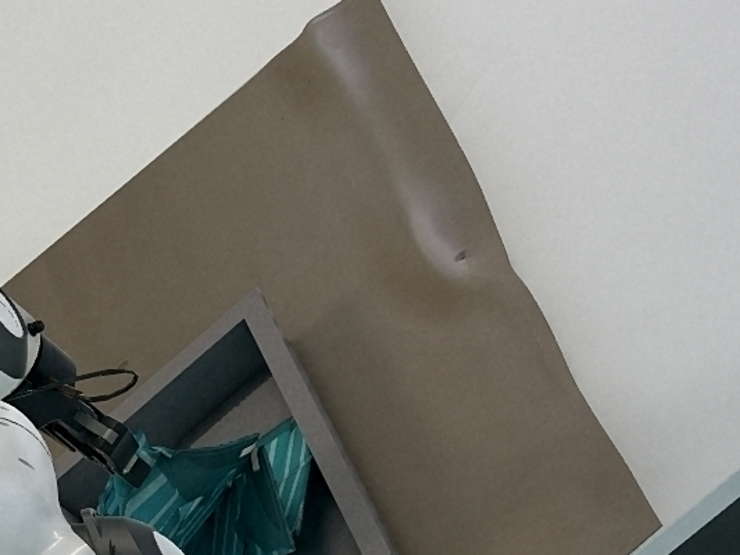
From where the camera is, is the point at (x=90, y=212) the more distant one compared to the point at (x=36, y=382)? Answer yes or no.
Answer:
Yes
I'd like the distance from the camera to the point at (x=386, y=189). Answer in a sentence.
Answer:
The camera is separated from the point at (x=386, y=189) by 4.57 meters.
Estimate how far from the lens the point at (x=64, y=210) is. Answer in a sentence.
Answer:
The z-distance from the camera to the point at (x=64, y=210) is 4.84 meters.
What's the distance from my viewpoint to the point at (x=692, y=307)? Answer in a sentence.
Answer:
The point at (x=692, y=307) appears at a camera distance of 4.26 meters.
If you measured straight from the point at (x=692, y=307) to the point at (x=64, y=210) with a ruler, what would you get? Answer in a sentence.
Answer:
As the crow flies, the point at (x=692, y=307) to the point at (x=64, y=210) is 0.80 meters.
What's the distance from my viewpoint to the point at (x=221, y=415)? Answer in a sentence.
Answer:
The point at (x=221, y=415) appears at a camera distance of 4.54 meters.
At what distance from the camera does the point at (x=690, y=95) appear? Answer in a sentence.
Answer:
From the viewpoint of this photo, the point at (x=690, y=95) is 4.40 meters away.
